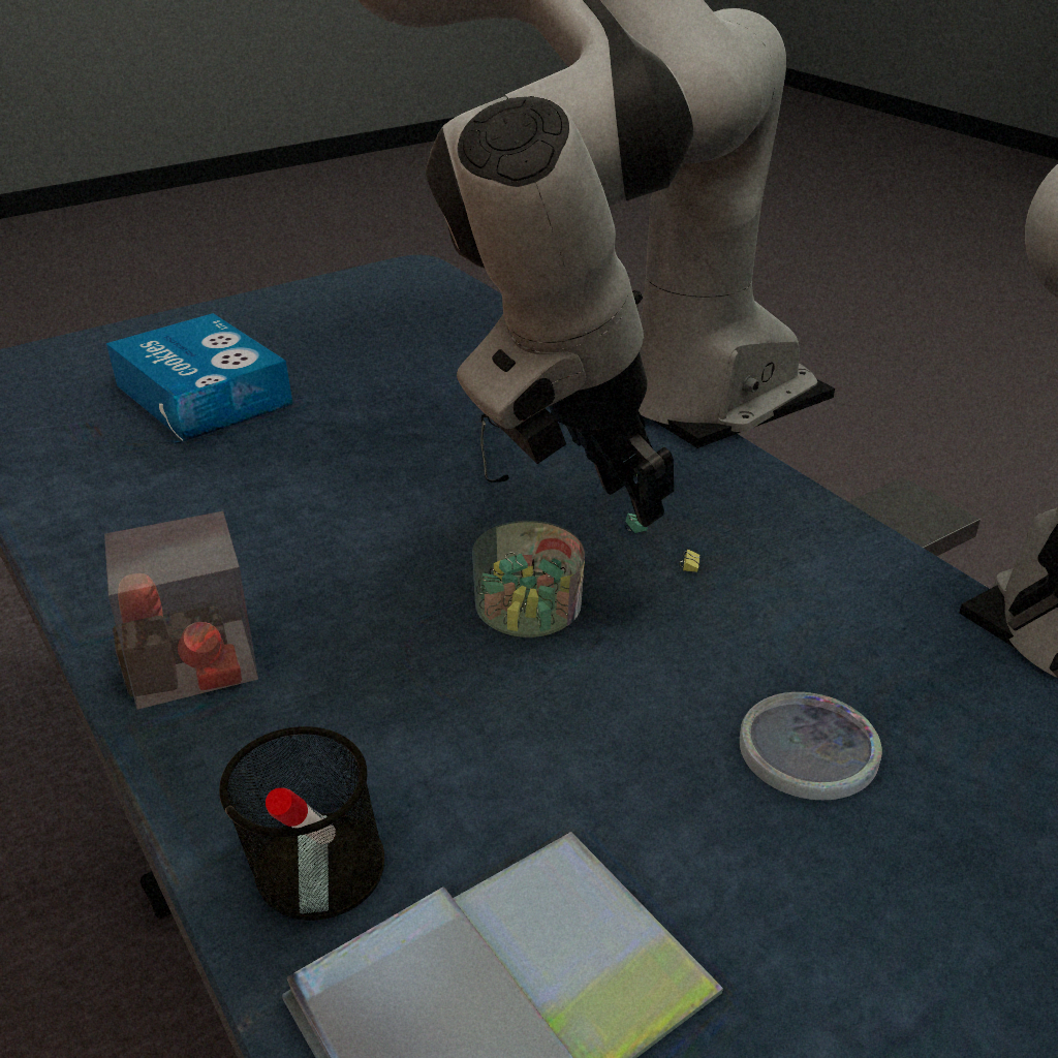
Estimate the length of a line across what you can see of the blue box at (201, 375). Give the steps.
True size ≈ 17.4 cm
Endpoints: (129, 396), (276, 355)
Size in the image = √((276 − 129)² + (396 − 355)²) = 153 px
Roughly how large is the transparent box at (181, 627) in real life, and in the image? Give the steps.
True size ≈ 13.3 cm
Endpoints: (161, 522), (194, 695)
Size in the image = √((194 − 161)² + (695 − 522)²) = 176 px
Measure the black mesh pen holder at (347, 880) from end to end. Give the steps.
True size ≈ 11.9 cm
Endpoints: (282, 729), (321, 919)
Size in the image = √((321 − 282)² + (919 − 729)²) = 194 px
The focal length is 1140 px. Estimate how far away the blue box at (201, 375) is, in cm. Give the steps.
Distance = focal length × true size / size in the image = 1140 × 17.4 / 153 = 129.6 cm
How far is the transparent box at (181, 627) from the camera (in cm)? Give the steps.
Distance = focal length × true size / size in the image = 1140 × 13.3 / 176 = 86.1 cm
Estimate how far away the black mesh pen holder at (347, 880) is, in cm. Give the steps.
Distance = focal length × true size / size in the image = 1140 × 11.9 / 194 = 69.9 cm
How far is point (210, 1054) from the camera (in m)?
1.424
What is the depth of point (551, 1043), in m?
0.614
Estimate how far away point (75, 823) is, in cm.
172.9
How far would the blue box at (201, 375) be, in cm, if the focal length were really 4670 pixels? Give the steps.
Distance = focal length × true size / size in the image = 4670 × 17.4 / 153 = 531.1 cm
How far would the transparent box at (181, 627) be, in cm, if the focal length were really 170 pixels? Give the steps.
Distance = focal length × true size / size in the image = 170 × 13.3 / 176 = 12.8 cm
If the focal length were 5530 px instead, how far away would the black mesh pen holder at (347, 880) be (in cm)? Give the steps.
Distance = focal length × true size / size in the image = 5530 × 11.9 / 194 = 339.2 cm
